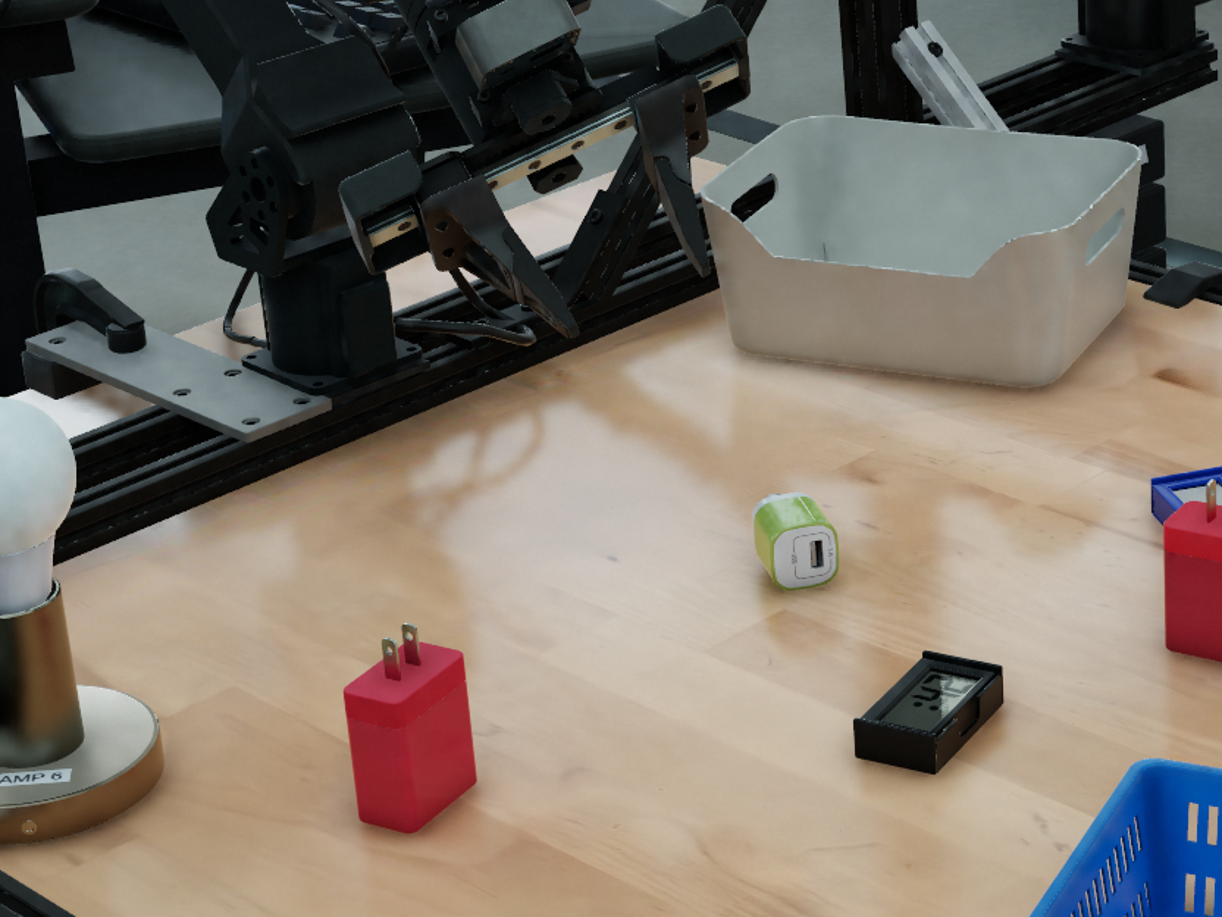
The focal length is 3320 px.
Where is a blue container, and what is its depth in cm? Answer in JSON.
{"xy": [1137, 792], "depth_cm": 112.2}
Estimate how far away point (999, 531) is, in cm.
143.7
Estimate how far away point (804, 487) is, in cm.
149.2
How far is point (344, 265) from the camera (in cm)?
155.1
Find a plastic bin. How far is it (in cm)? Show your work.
Position in the image: (1047, 274)
Edge pixels: (708, 232), (1129, 268)
Size in pixels = √((1129 - 708)² + (268 - 232)²) = 423 px
True size ≈ 20.7 cm
Distance from the camera = focal length × true size / size in pixels = 3320 × 20.7 / 423 = 162.5 cm
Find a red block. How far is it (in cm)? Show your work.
Position in the image: (382, 710)
Edge pixels: (400, 646), (420, 828)
Size in pixels = √((420 - 400)² + (828 - 646)²) = 183 px
True size ≈ 6.8 cm
Distance from the camera = focal length × true size / size in pixels = 3320 × 6.8 / 183 = 123.4 cm
